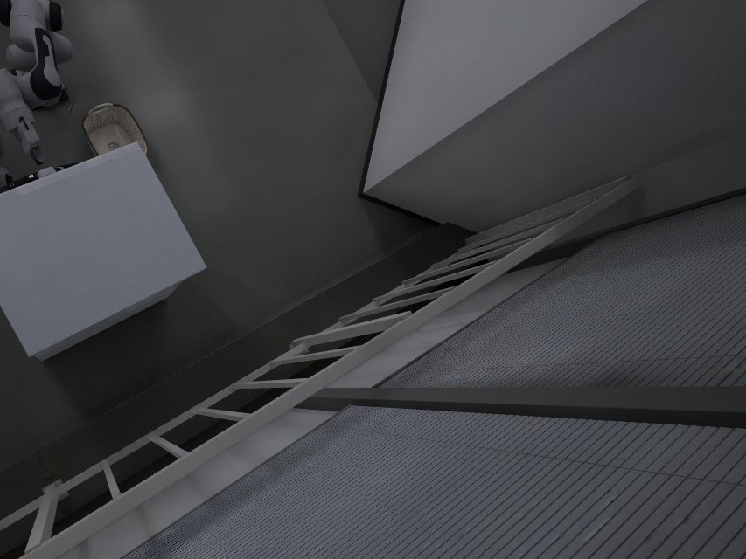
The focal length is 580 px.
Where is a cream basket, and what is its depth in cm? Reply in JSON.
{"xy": [100, 142], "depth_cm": 271.5}
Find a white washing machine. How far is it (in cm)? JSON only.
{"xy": [80, 279], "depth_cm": 176.9}
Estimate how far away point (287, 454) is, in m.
1.875
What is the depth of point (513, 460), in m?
1.096
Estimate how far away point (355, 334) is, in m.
2.176
